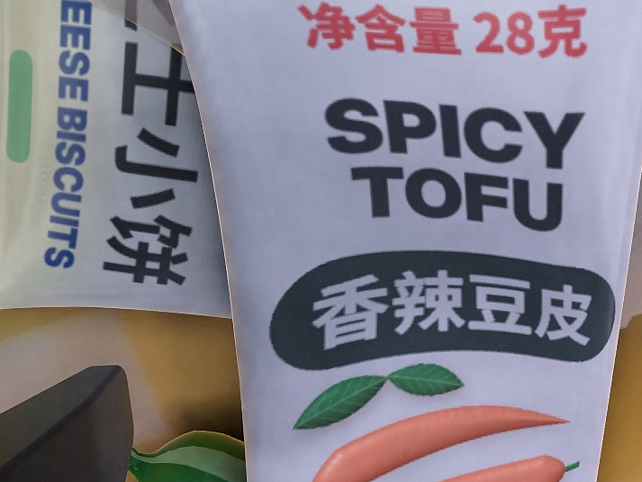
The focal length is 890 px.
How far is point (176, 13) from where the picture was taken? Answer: It's about 9.5 cm away.
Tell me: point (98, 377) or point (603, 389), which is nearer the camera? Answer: Point (98, 377), by the look of it.
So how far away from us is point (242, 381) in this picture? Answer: Point (242, 381) sits about 11.7 cm away.
